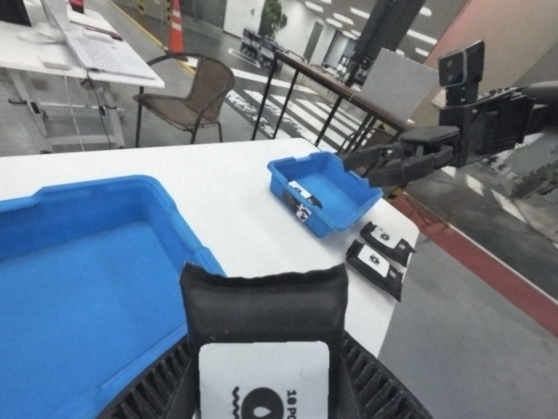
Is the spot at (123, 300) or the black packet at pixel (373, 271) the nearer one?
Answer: the spot at (123, 300)
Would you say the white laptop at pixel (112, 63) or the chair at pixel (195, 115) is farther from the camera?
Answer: the chair
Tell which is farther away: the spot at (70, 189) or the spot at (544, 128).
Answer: the spot at (544, 128)
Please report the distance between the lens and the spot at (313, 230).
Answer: approx. 17.0 inches
